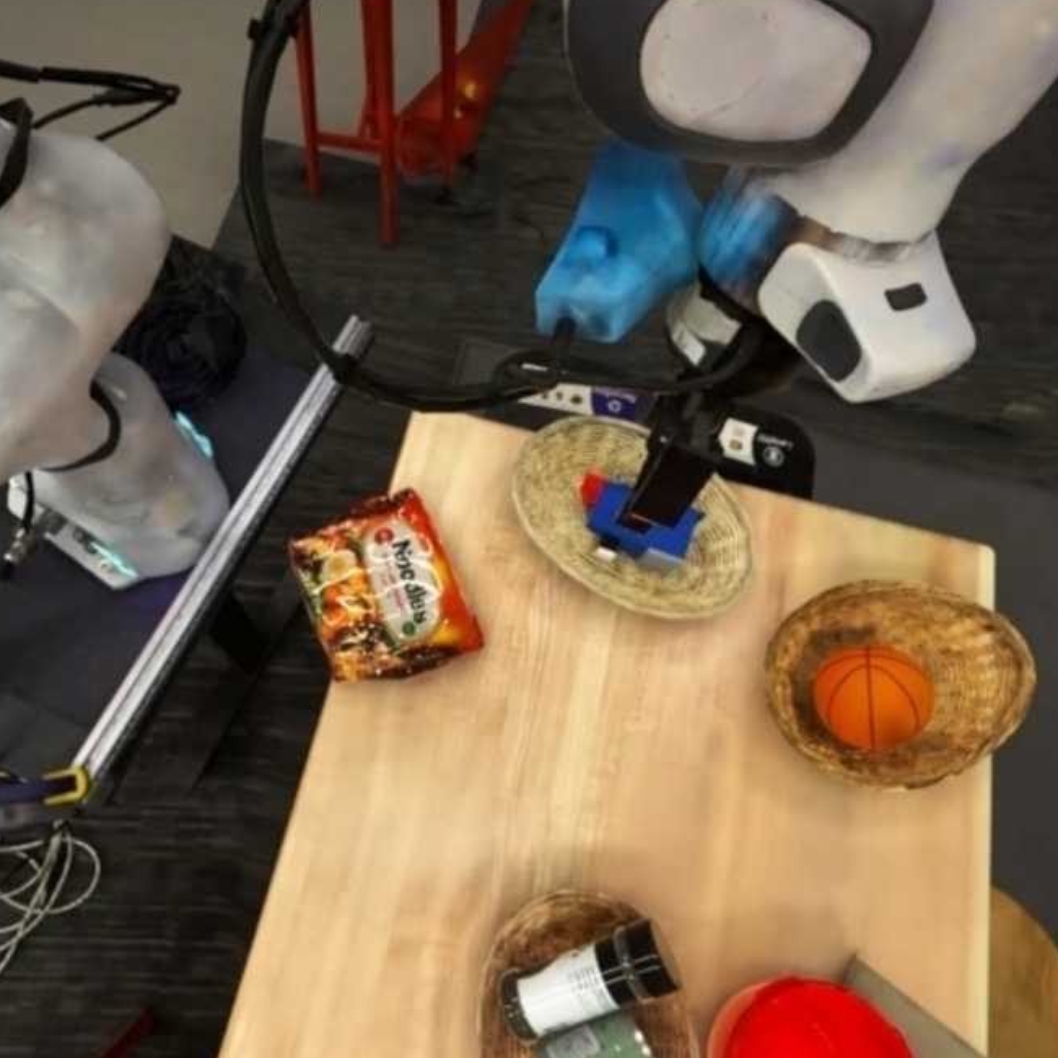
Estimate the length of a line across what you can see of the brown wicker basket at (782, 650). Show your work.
Physical size: about 23.4 cm
Edges: (763, 685), (1033, 685)
Apparent size = 1033 - 763 = 270 px
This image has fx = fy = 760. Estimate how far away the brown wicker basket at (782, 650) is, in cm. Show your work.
Depth = focal length * physical size / apparent size = 760 * 23.4 / 270 = 65.9 cm
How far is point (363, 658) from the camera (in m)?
0.635
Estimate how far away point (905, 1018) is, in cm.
61.2
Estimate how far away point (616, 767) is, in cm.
65.9
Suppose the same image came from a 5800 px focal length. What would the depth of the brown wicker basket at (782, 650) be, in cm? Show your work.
Depth = focal length * physical size / apparent size = 5800 * 23.4 / 270 = 502.7 cm
